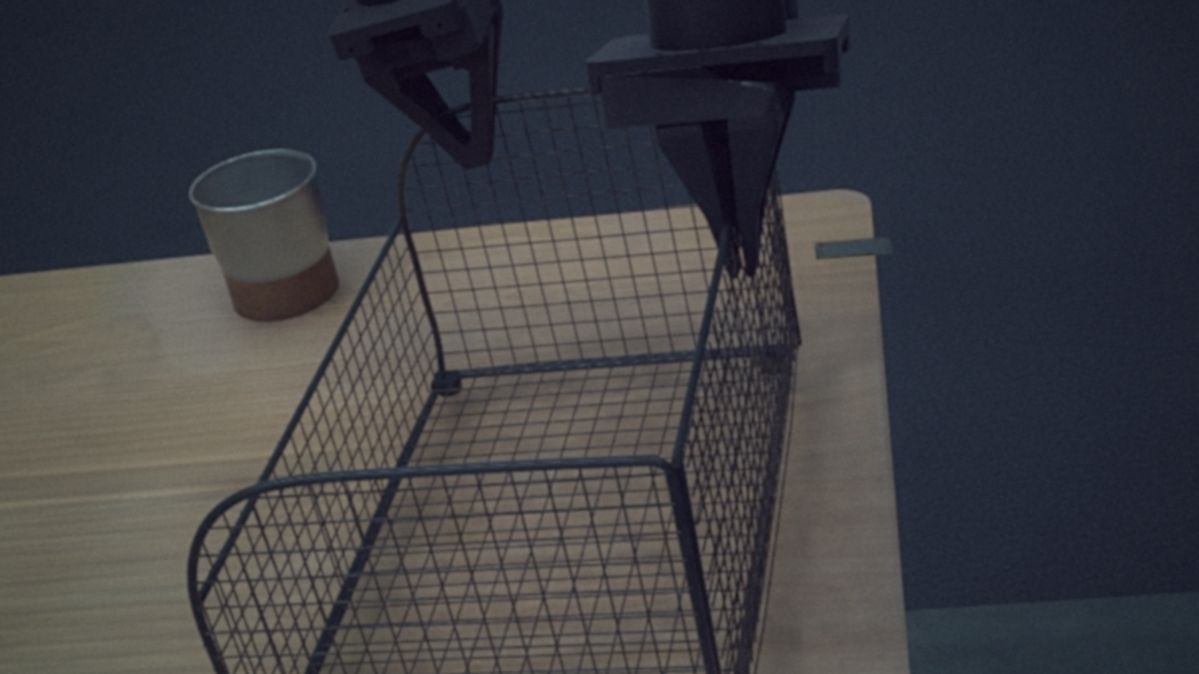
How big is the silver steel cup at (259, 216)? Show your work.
True span: about 11.0 cm
Edge pixels: (247, 154), (281, 320)
Span in the image = sqrt((281 - 247)^2 + (320 - 154)^2) = 169 px
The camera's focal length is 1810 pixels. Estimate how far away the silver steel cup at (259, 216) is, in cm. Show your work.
Distance = focal length * true span / span in the image = 1810 * 11.0 / 169 = 117.8 cm
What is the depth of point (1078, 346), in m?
2.01
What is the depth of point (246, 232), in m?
1.08
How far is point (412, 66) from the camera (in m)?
0.89
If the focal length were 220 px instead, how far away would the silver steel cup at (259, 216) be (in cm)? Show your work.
Distance = focal length * true span / span in the image = 220 * 11.0 / 169 = 14.3 cm
